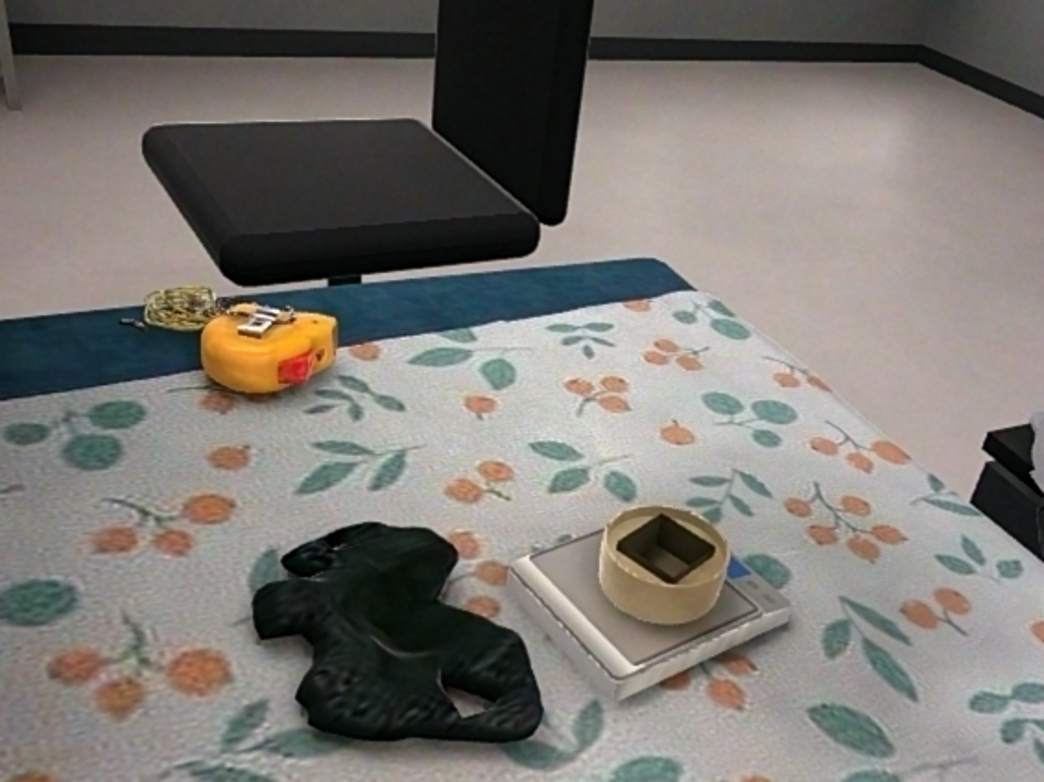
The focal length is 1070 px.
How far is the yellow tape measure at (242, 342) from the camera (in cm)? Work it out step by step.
True size ≈ 12.6 cm
Edges: (147, 321), (329, 363)
Apparent size = √((329 - 147)² + (363 - 321)²) = 187 px
Distance = focal length × true size / apparent size = 1070 × 12.6 / 187 = 72.1 cm
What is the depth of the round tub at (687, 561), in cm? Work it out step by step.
True size ≈ 6.6 cm
Edges: (601, 549), (724, 580)
Apparent size = √((724 - 601)² + (580 - 549)²) = 127 px
Distance = focal length × true size / apparent size = 1070 × 6.6 / 127 = 55.6 cm
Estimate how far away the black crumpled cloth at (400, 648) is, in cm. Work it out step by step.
True size ≈ 8.8 cm
Edges: (302, 704), (469, 610)
Apparent size = √((469 - 302)² + (704 - 610)²) = 192 px
Distance = focal length × true size / apparent size = 1070 × 8.8 / 192 = 49.0 cm
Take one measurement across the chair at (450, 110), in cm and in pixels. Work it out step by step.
True size ≈ 60.3 cm
Edges: (223, 275), (593, 7)
Apparent size = √((593 - 223)² + (275 - 7)²) = 457 px
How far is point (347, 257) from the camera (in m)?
1.415
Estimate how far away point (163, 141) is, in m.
1.555
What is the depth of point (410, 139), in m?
1.738
